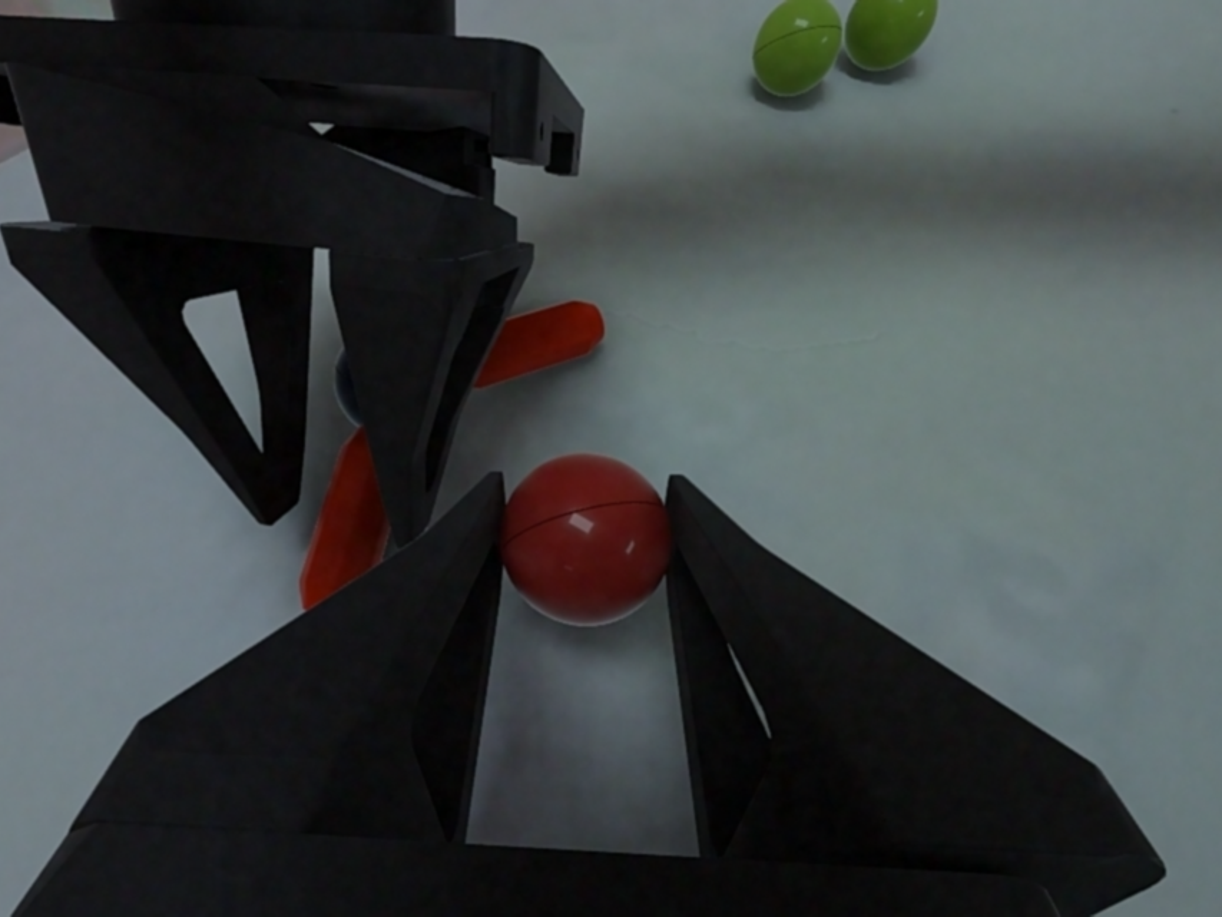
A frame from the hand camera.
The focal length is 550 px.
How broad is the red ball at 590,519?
around 3.3 centimeters

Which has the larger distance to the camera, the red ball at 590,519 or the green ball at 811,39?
the green ball

